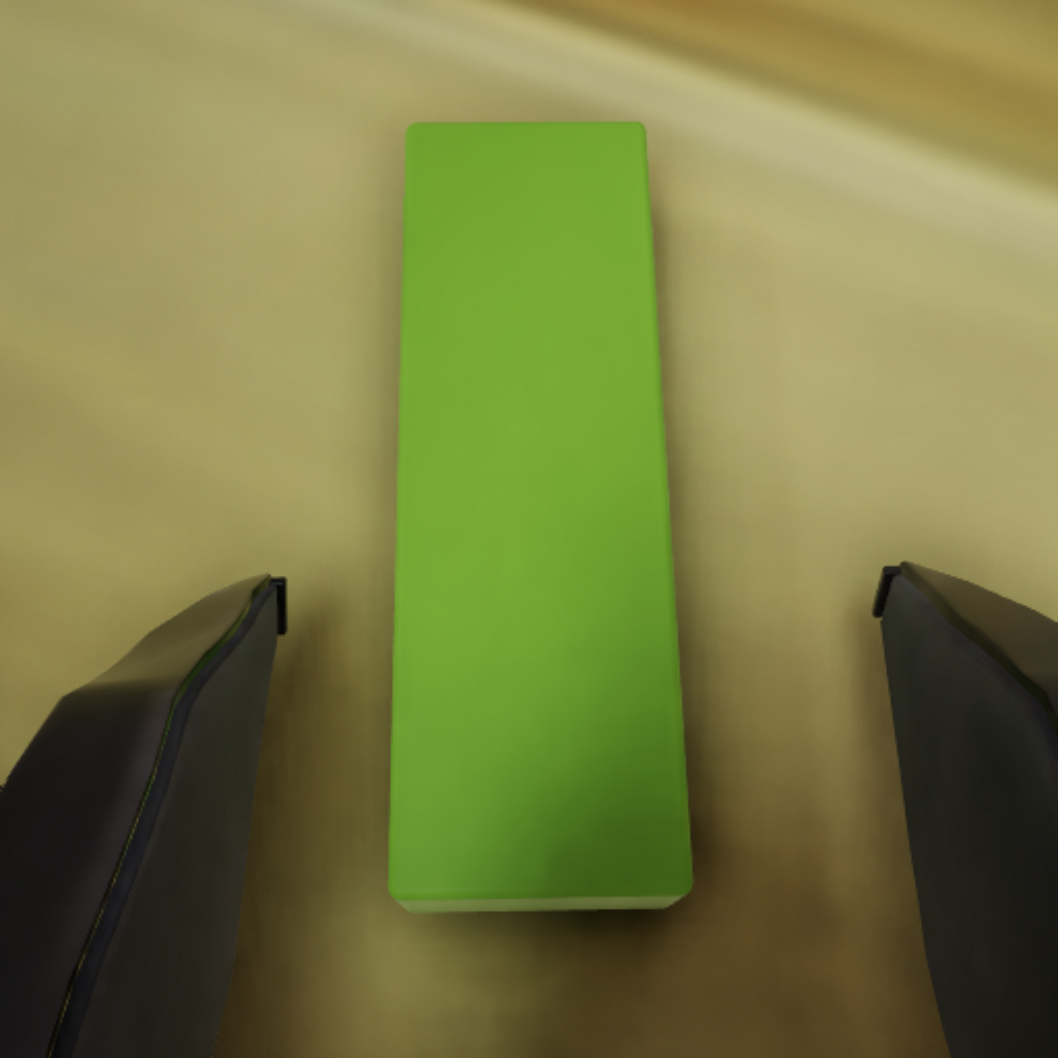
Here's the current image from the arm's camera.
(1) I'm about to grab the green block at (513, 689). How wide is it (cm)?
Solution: 2.3 cm
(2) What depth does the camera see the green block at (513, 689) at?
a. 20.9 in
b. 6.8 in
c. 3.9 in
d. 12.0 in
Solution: c.
